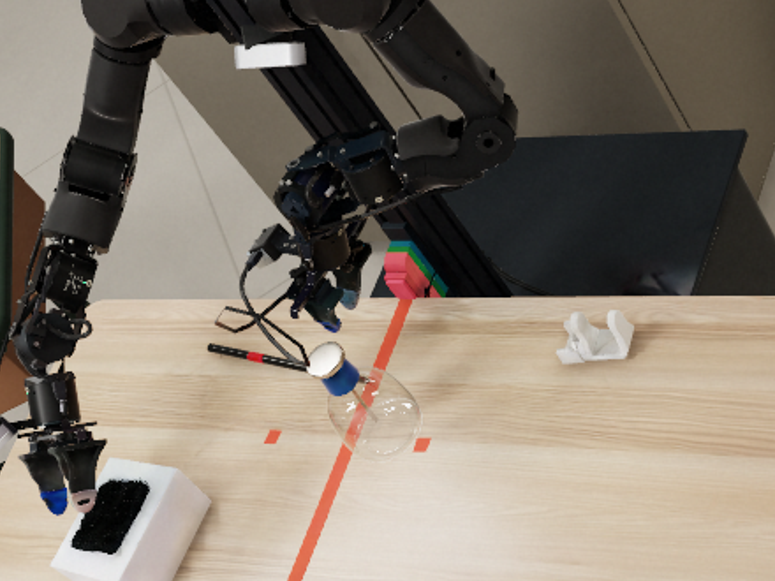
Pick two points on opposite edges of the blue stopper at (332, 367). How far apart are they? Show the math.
Real span ≈ 6.3 cm
Opposite edges: (313, 348), (353, 389)
Span in pixels = √((353 − 313)² + (389 − 348)²) = 57 px
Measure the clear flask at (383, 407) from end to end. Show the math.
Real span ≈ 9.4 cm
Opposite edges: (346, 445), (405, 386)
Span in pixels = √((405 − 346)² + (445 − 386)²) = 83 px
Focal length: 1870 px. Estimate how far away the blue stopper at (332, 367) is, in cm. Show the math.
Depth = focal length × real span / span in pixels = 1870 × 6.3 / 57 = 206.7 cm
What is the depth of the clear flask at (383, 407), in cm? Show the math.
Depth = focal length × real span / span in pixels = 1870 × 9.4 / 83 = 211.8 cm
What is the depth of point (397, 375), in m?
2.221
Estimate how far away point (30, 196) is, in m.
2.998
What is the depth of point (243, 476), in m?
2.239
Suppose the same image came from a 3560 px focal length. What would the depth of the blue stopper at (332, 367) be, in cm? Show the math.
Depth = focal length × real span / span in pixels = 3560 × 6.3 / 57 = 393.5 cm
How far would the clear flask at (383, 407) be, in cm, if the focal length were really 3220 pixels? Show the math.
Depth = focal length × real span / span in pixels = 3220 × 9.4 / 83 = 364.7 cm
